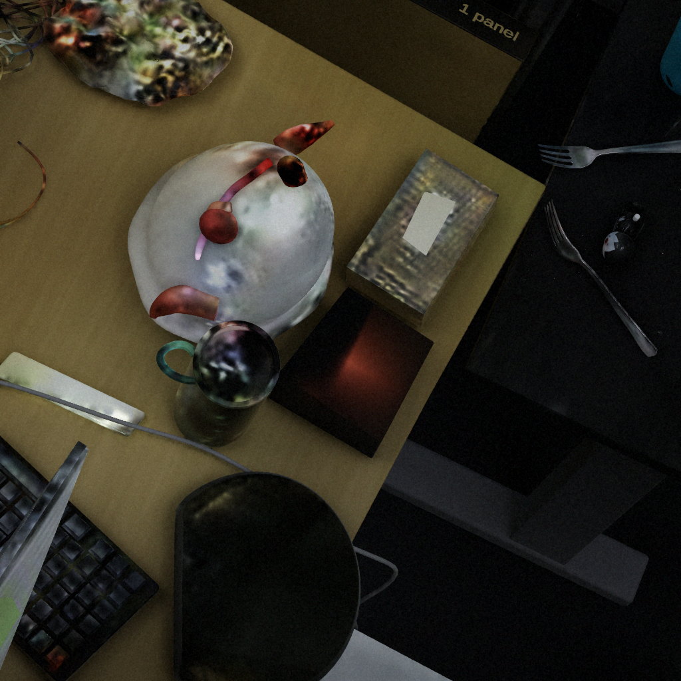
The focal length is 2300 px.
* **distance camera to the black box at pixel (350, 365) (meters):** 2.13
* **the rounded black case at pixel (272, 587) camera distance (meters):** 2.03
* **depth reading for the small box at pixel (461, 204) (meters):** 2.23
